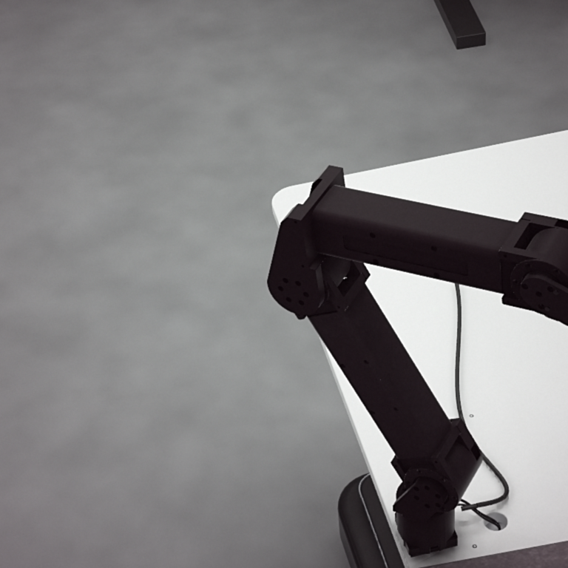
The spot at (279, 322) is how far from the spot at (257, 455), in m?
about 0.3 m
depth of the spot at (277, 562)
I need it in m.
about 2.6 m
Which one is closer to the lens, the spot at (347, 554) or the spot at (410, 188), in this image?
the spot at (410, 188)
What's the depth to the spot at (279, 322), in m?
about 3.1 m
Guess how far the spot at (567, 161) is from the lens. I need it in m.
about 2.2 m
